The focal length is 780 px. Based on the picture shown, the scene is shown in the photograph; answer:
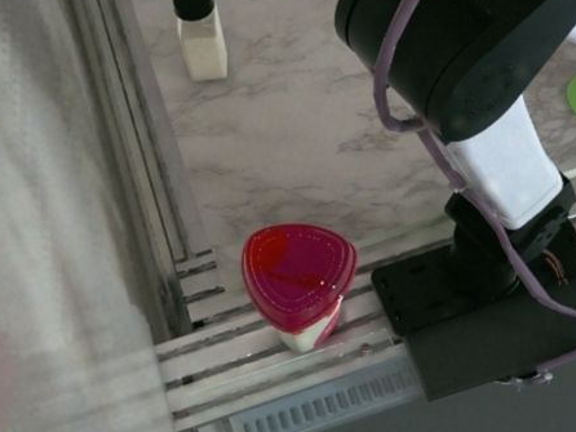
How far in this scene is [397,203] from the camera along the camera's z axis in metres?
0.804

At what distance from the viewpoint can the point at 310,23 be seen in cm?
95.2

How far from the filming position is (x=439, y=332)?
70.2 cm

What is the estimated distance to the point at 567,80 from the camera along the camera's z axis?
870mm

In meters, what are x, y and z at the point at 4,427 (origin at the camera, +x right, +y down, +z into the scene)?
(-0.096, 0.072, 0.262)

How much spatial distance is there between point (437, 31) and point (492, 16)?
2.9cm

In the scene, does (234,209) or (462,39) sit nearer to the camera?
(462,39)

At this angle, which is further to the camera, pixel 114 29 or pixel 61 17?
pixel 114 29

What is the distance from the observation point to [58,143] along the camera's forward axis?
22.99 inches

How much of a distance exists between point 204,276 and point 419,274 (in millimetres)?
219

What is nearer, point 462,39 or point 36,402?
point 36,402

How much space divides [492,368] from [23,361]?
0.473 m

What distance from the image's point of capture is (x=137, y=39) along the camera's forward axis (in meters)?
0.991

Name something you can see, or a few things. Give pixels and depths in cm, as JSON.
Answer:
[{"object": "white bottle", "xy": [199, 44], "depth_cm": 86.9}]

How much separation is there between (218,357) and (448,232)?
267 mm

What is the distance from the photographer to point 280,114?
88.1cm

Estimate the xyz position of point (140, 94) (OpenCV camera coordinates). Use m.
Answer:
(-0.178, -0.146, 0.953)

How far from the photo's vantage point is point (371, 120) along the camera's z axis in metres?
0.865
